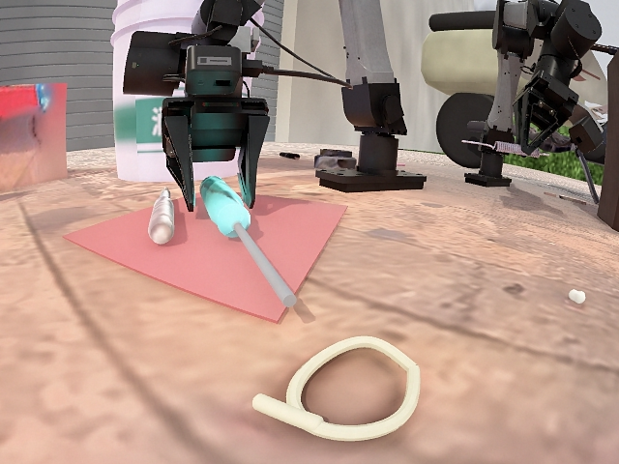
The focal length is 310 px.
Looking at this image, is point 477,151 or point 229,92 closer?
point 229,92

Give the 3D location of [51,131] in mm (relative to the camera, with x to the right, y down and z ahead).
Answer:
(-490, -190, 433)

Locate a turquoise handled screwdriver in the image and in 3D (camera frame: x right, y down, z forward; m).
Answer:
(232, 217), at (-0.048, -0.009, 0.194)

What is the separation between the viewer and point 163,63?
0.893 ft

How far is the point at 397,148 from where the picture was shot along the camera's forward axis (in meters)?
0.460

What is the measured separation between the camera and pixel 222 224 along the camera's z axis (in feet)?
0.645

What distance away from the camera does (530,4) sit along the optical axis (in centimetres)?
30.4

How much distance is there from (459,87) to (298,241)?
144.1cm

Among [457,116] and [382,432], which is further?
[457,116]

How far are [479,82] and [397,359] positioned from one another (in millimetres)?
1459

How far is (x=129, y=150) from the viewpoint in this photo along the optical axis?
1.406 ft

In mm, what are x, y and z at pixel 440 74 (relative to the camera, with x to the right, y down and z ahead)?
(617, -740, 1263)

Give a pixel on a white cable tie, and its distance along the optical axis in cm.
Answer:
[294, 418], 7.3 cm

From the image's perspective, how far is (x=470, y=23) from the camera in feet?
3.601

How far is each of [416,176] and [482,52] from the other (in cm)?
107.5

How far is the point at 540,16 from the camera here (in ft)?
0.968

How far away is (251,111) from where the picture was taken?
269 mm

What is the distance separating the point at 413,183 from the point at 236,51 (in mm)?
379

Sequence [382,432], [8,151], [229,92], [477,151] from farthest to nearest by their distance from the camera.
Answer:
[477,151] > [8,151] > [229,92] > [382,432]
